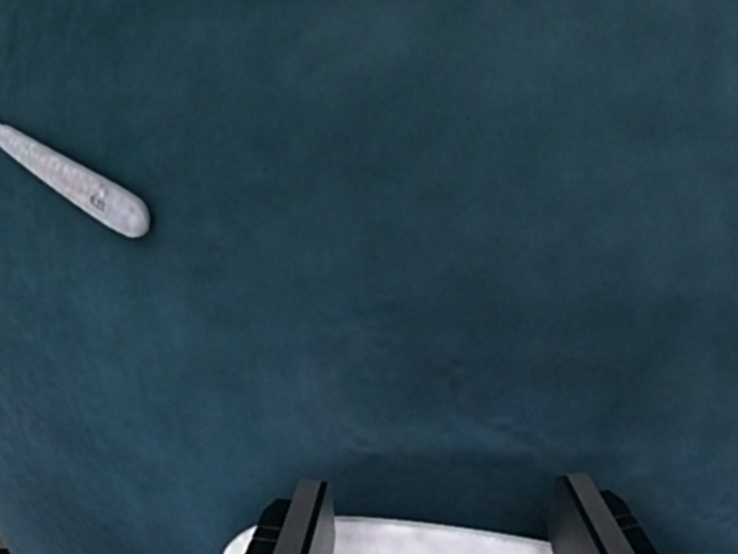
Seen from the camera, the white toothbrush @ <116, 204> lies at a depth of 158 millimetres.
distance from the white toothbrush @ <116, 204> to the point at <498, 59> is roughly 132 millimetres
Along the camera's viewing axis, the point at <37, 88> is 177 millimetres out.
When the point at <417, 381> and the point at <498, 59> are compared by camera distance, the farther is the point at <417, 381>.
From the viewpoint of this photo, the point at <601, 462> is 125 millimetres away.
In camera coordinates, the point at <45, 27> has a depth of 168 millimetres.
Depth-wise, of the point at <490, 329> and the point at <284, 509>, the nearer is the point at <284, 509>.
